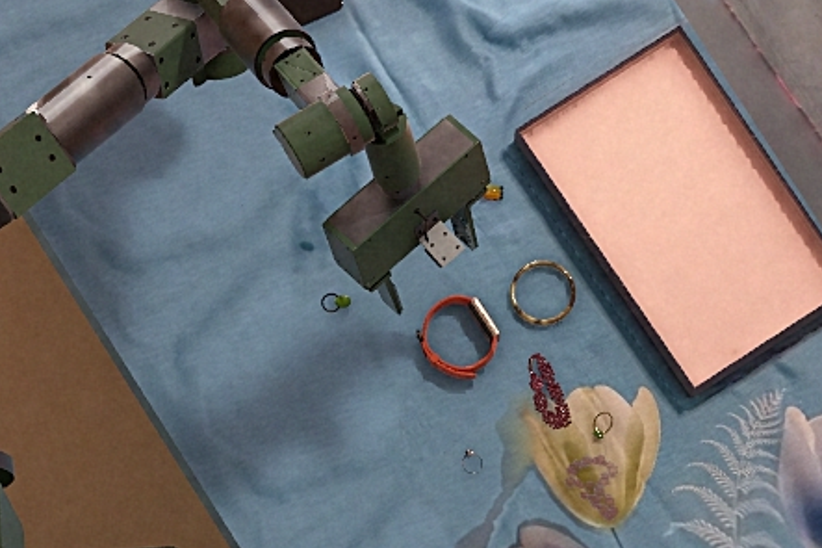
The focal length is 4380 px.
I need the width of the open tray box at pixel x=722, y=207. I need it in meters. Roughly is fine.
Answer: 0.2 m
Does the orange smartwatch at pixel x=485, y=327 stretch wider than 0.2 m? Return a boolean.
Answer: false
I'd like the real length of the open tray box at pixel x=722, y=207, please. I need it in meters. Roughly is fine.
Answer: 0.3 m
